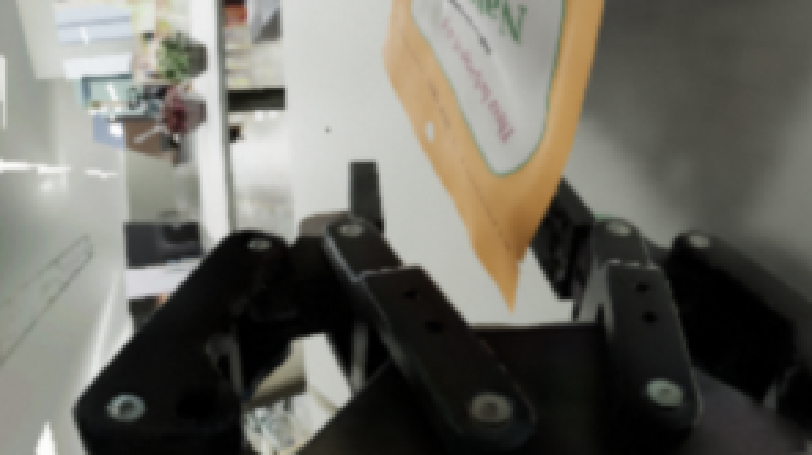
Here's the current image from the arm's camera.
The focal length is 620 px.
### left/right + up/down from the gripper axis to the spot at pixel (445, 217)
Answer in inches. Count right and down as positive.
0.9, 2.8

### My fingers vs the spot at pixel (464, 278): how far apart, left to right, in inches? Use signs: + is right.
1.2

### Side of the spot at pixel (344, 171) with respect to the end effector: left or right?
left

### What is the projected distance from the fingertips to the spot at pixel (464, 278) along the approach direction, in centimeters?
9.0

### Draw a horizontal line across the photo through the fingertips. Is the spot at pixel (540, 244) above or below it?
below

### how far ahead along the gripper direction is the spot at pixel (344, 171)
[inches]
10.8

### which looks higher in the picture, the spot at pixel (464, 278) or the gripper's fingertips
the gripper's fingertips

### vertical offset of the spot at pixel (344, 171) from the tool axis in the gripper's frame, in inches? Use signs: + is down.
4.5

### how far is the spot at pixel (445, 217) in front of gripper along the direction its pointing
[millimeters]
117

